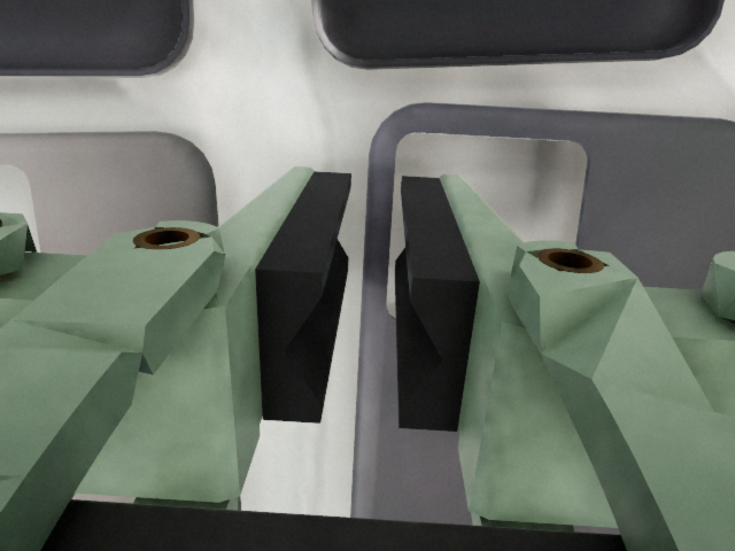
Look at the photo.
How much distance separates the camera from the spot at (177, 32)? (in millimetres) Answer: 104 mm, roughly.
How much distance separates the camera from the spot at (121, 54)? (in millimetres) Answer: 105 mm, roughly.
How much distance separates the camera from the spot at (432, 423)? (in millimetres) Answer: 65 mm, roughly.
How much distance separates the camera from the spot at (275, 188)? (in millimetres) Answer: 85 mm, roughly.
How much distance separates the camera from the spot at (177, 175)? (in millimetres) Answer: 104 mm, roughly.
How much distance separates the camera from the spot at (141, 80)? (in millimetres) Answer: 108 mm, roughly.
